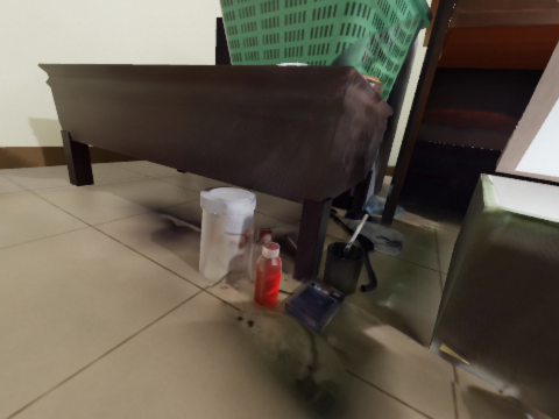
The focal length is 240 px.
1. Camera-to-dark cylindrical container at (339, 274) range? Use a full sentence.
Looking through the camera, the dark cylindrical container at (339, 274) is about 48 centimetres away.
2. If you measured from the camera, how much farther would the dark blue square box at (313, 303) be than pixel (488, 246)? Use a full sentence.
Relative to pixel (488, 246), the dark blue square box at (313, 303) is further back by 13 centimetres.
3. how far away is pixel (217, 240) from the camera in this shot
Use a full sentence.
Relative to the camera, pixel (217, 240) sits at a depth of 46 centimetres.
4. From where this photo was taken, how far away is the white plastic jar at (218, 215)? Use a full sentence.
The camera is separated from the white plastic jar at (218, 215) by 45 centimetres.
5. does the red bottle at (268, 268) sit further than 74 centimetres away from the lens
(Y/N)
N
